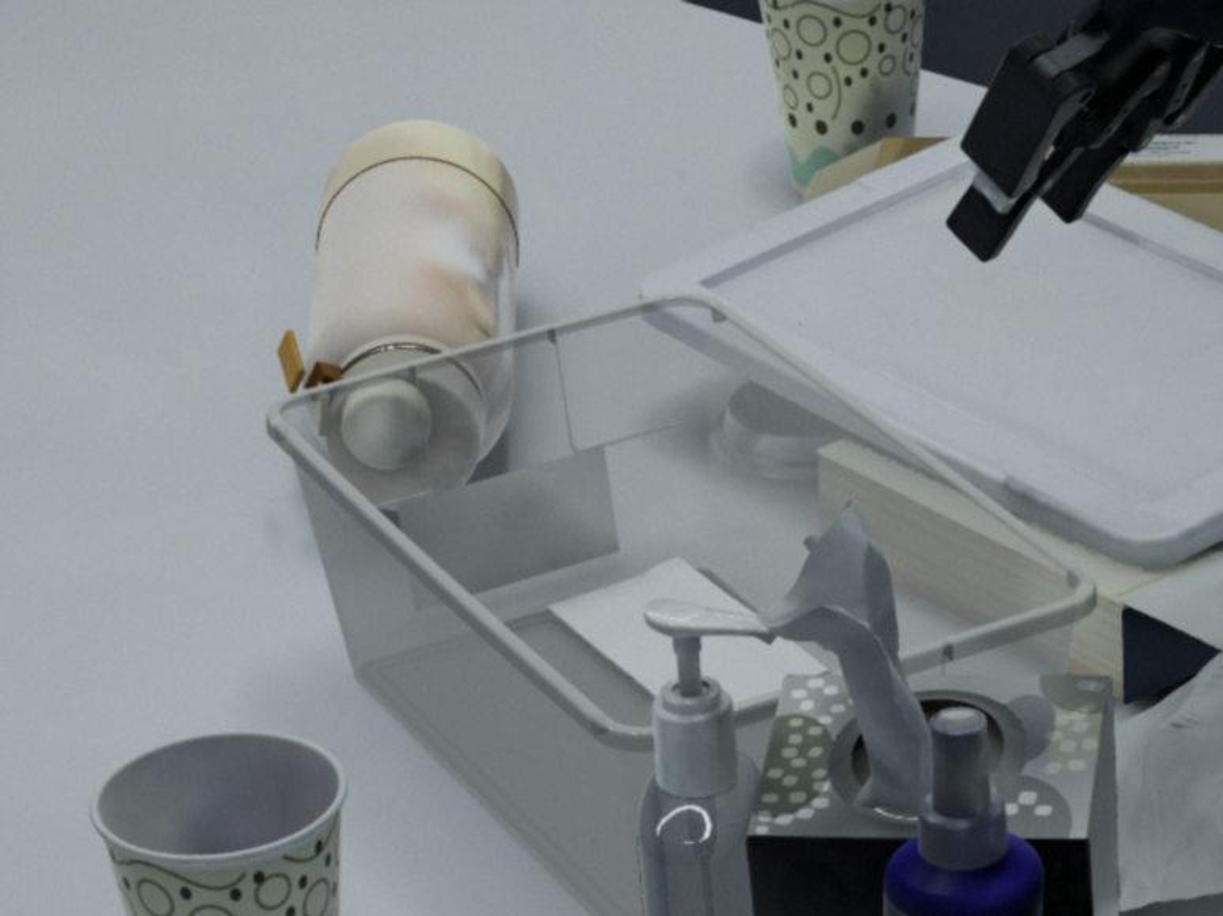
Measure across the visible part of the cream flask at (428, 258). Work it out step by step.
Actual size: about 9.0 cm
Opposite edges: (316, 252), (518, 263)
Apparent size = sqrt((518 - 316)^2 + (263 - 252)^2) = 202 px
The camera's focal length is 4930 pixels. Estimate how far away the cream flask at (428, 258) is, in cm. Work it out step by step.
Depth = focal length * actual size / apparent size = 4930 * 9.0 / 202 = 219.7 cm
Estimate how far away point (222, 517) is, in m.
2.115
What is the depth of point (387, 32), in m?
2.601
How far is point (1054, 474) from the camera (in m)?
1.975
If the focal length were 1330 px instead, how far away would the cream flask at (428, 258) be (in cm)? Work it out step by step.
Depth = focal length * actual size / apparent size = 1330 * 9.0 / 202 = 59.3 cm
